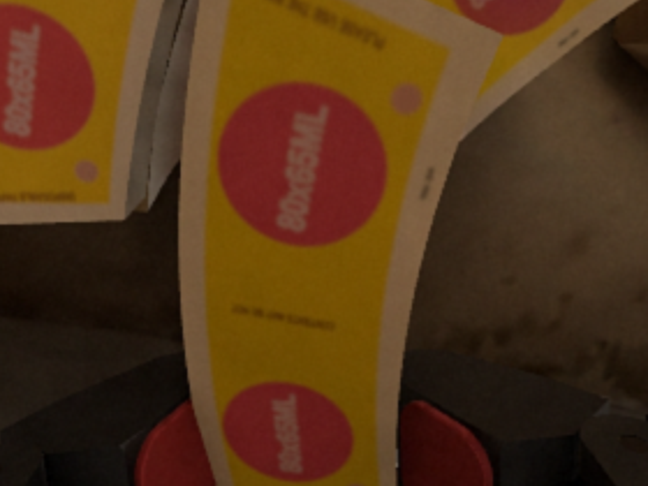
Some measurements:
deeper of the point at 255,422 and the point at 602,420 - The point at 255,422.
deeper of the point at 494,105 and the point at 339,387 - The point at 494,105.
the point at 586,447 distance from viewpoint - 4 in.
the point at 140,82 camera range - 5 in.
